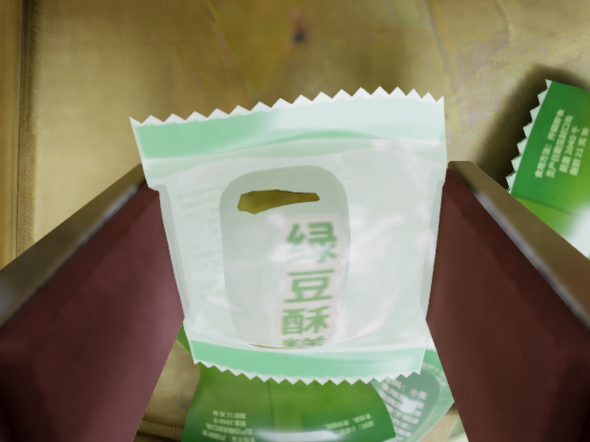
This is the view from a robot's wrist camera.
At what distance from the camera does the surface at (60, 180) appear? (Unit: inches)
Approximately 4.1 inches
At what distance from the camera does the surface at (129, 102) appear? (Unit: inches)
Approximately 3.8 inches
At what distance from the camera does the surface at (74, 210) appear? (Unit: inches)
Approximately 4.2 inches
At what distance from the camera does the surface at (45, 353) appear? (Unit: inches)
Approximately 1.4 inches
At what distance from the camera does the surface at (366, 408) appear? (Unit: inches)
Approximately 4.4 inches
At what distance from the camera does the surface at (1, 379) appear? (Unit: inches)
Approximately 1.4 inches
